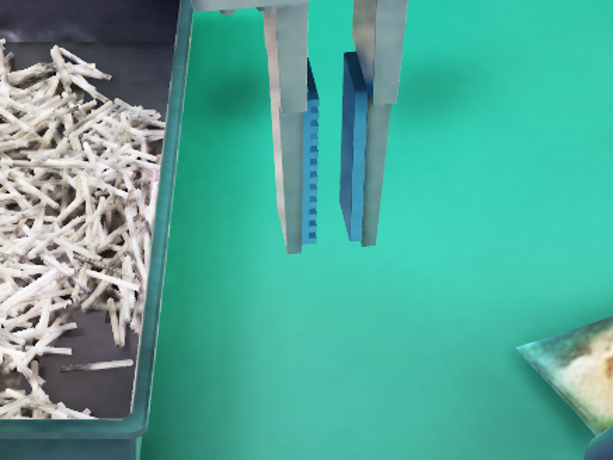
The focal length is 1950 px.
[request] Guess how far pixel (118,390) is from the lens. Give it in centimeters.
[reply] The camera is 65.8 cm from pixel (118,390).
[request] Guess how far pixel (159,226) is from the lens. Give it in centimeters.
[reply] The camera is 65.9 cm from pixel (159,226).
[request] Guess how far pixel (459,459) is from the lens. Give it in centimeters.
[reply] The camera is 63.7 cm from pixel (459,459).
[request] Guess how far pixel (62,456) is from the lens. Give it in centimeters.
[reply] The camera is 61.2 cm from pixel (62,456).
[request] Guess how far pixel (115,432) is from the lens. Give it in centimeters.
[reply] The camera is 59.6 cm from pixel (115,432).
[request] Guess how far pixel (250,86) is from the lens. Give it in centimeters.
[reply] The camera is 77.4 cm from pixel (250,86).
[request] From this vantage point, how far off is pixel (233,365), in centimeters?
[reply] Maybe 66.9 cm.
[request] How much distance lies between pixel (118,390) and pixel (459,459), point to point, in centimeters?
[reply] Around 11.7 cm, point to point.
